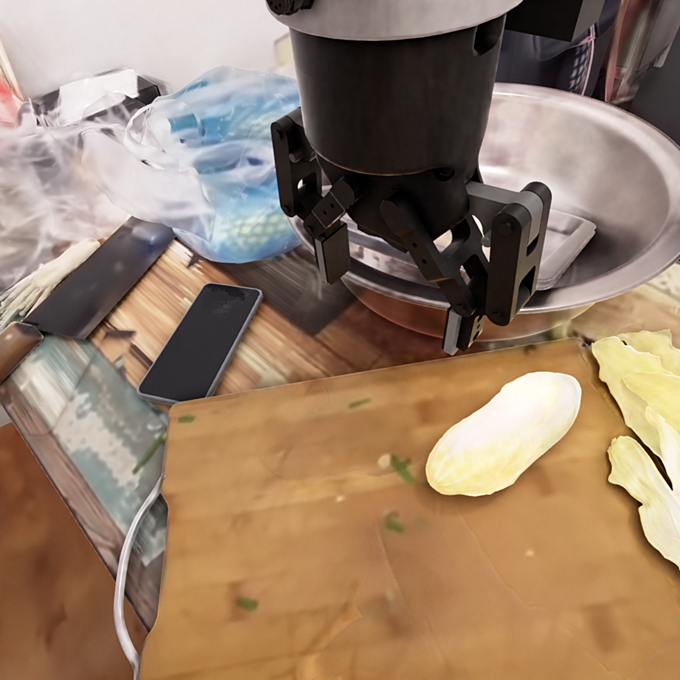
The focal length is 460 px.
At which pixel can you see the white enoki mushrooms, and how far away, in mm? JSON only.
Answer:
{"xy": [20, 292], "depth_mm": 513}

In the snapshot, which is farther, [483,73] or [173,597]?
[173,597]

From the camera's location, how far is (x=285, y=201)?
0.264 metres

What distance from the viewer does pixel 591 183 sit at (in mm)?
496

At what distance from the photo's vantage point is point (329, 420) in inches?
14.26

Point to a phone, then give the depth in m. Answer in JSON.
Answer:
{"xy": [188, 374], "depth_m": 0.419}

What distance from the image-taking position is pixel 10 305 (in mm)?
499

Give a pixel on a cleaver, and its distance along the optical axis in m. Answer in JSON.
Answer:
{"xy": [83, 301], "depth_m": 0.495}

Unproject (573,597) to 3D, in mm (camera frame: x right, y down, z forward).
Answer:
(139, 153, 272)

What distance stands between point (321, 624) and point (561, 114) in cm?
53.7

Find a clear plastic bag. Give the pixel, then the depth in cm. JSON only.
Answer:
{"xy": [107, 183], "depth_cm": 52.3}

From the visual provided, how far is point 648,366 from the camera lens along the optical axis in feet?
1.187

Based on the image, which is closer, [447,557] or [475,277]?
[475,277]

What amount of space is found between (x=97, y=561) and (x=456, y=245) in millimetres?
630

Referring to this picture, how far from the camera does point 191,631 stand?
279mm

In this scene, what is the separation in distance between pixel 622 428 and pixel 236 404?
0.298m

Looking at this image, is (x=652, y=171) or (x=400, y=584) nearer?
(x=400, y=584)

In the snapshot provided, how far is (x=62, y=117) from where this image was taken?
1.995ft

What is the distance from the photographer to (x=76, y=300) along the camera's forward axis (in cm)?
49.7

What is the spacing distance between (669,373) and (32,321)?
59.8 centimetres

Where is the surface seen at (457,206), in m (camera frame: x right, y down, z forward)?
(0.047, -0.054, 0.184)
